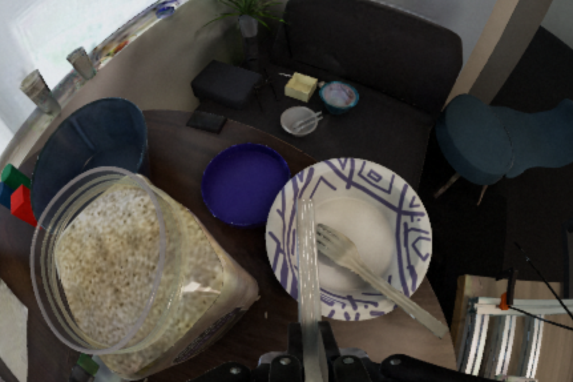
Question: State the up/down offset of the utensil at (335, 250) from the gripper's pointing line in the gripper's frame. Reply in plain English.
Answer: 34 mm up.

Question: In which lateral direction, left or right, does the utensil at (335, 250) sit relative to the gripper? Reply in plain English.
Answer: I'd say right.

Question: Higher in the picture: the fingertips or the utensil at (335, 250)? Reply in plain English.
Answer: In the picture, the utensil at (335, 250) appears higher than the fingertips.

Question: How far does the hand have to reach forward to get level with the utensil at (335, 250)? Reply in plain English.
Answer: 81 mm more.

